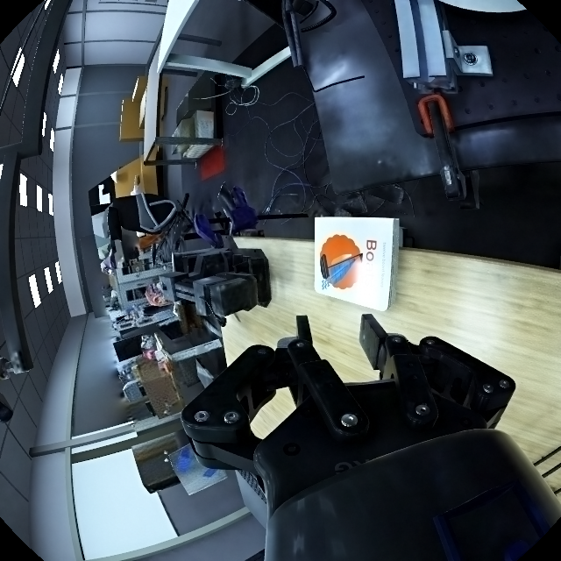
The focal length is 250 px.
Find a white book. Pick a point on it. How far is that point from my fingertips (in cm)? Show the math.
Where the fingertips would meet: at (333, 326), depth ≈ 16.8 cm
White book: at (354, 267), depth ≈ 25.0 cm
Forward = object depth - fingertip depth = 25.0 - 16.8 = 8.2 cm
Right of the fingertips ≈ 3.9 cm
Down from the fingertips ≈ -4.5 cm
Distance = √(forward² + right² + down²) = √(8.2² + 3.9² + (-4.5)²) = 10.1 cm
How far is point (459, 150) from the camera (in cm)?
18.2
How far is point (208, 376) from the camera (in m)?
1.059
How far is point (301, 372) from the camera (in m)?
0.097
